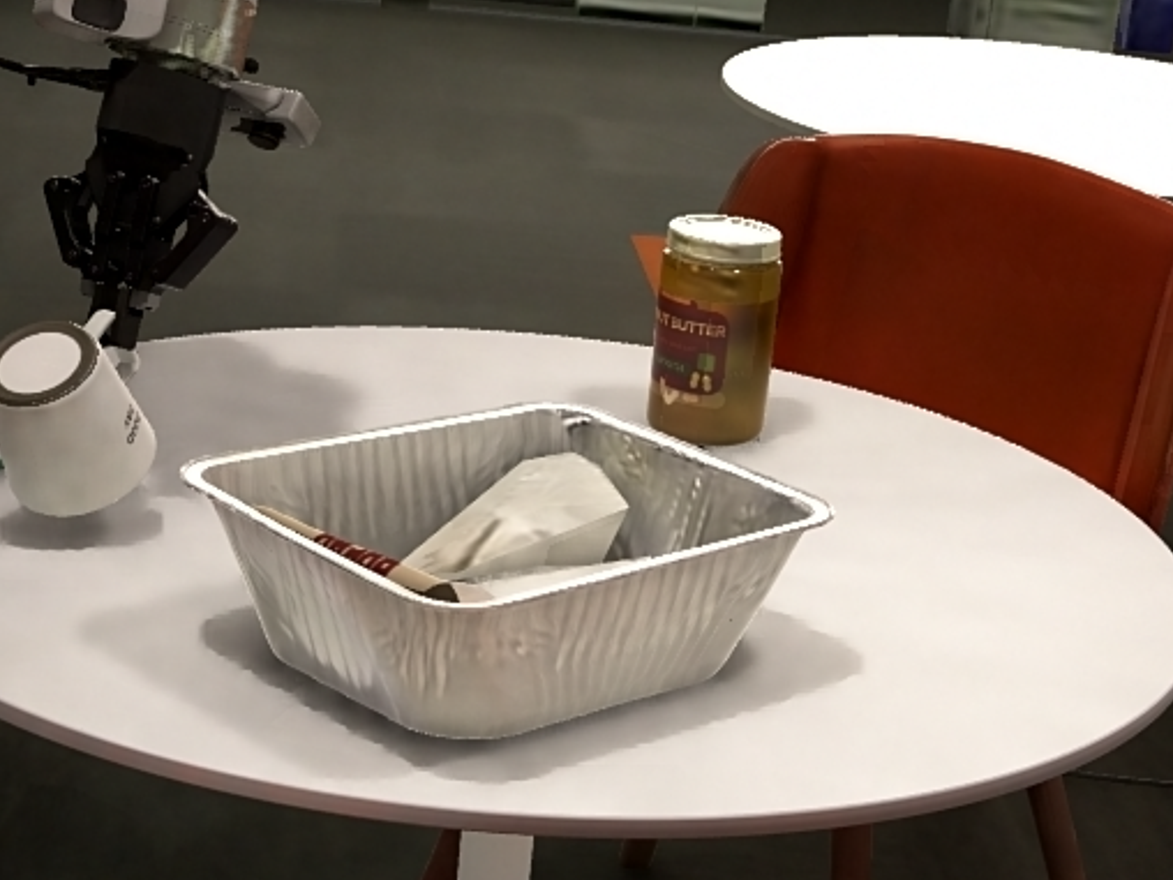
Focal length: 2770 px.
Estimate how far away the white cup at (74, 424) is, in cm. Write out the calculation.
True size: about 11.9 cm
Edges: (44, 321), (99, 508)
Apparent size = sqrt((99 - 44)^2 + (508 - 321)^2) = 195 px
Depth = focal length * true size / apparent size = 2770 * 11.9 / 195 = 169.0 cm
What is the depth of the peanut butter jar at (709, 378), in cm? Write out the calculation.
True size: about 13.7 cm
Edges: (703, 445), (721, 263)
Apparent size = sqrt((721 - 703)^2 + (445 - 263)^2) = 183 px
Depth = focal length * true size / apparent size = 2770 * 13.7 / 183 = 207.4 cm
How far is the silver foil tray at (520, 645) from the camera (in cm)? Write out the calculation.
True size: about 33.7 cm
Edges: (256, 612), (833, 515)
Apparent size = sqrt((833 - 256)^2 + (612 - 515)^2) = 585 px
Depth = focal length * true size / apparent size = 2770 * 33.7 / 585 = 159.6 cm
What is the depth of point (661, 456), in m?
1.73
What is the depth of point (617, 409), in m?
2.11
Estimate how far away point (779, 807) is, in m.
1.48
